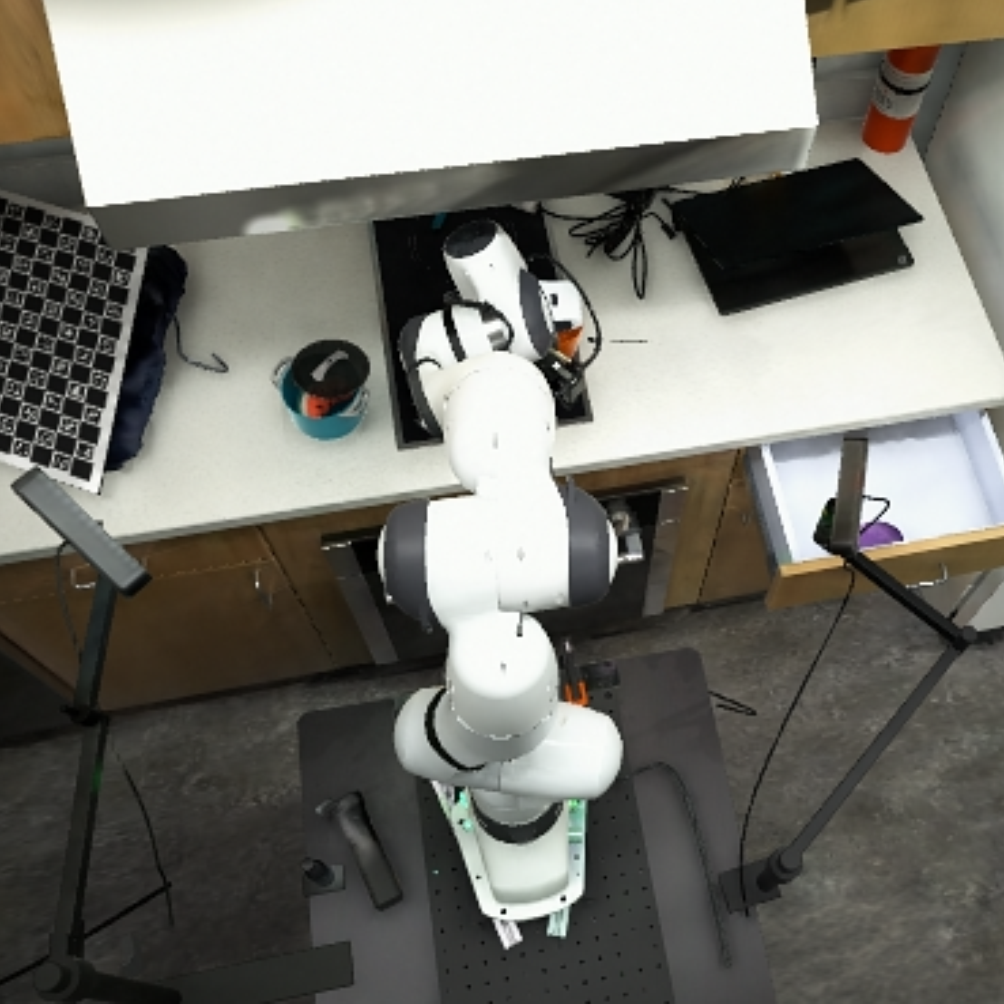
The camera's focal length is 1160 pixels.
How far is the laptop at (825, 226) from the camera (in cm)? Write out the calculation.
Actual size ≈ 37.1 cm
Edges: (694, 260), (911, 205)
Size in pixels = √((911 - 694)² + (260 - 205)²) = 224 px
Depth = focal length × actual size / size in pixels = 1160 × 37.1 / 224 = 192.1 cm
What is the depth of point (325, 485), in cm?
172.5
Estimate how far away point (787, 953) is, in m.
2.309
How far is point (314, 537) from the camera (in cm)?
184.1
